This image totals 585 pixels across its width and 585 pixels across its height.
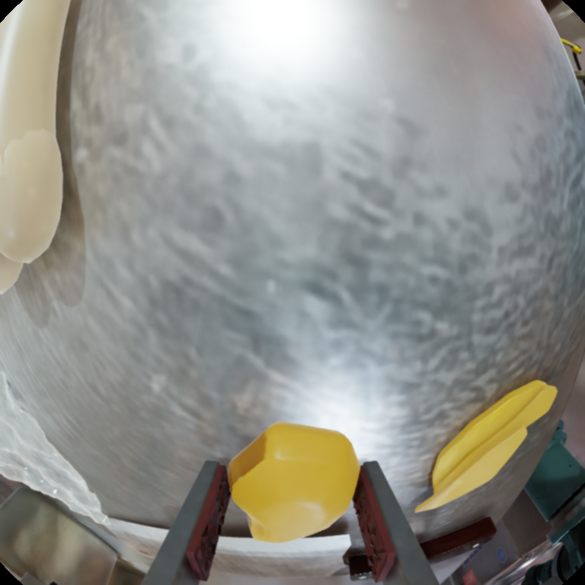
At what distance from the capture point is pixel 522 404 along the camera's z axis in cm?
8.4

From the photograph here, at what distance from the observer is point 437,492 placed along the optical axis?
0.09m

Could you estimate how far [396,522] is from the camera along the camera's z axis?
0.164 ft

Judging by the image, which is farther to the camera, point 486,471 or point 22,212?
point 486,471

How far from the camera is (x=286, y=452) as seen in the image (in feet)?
0.21

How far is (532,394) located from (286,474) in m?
0.11

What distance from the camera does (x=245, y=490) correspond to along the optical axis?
0.07 meters

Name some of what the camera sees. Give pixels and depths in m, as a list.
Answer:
- crumpled clear plastic wrap [26, 452]: 0.087 m
- yellow slice [485, 464]: 0.085 m

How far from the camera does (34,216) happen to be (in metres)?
0.05

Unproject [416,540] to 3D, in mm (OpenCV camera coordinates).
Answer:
(30, 61, 42)

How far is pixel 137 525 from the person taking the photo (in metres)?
0.11

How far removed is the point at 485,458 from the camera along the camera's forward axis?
0.275 ft

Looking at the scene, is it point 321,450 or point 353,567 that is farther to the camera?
point 353,567

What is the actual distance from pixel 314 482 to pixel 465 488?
0.09 metres

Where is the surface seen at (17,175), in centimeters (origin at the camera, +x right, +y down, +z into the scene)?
(-7.1, -3.0, 4.0)

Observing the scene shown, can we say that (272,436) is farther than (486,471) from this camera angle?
No

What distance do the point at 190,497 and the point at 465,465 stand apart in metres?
0.11

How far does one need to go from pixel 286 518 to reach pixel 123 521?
153mm
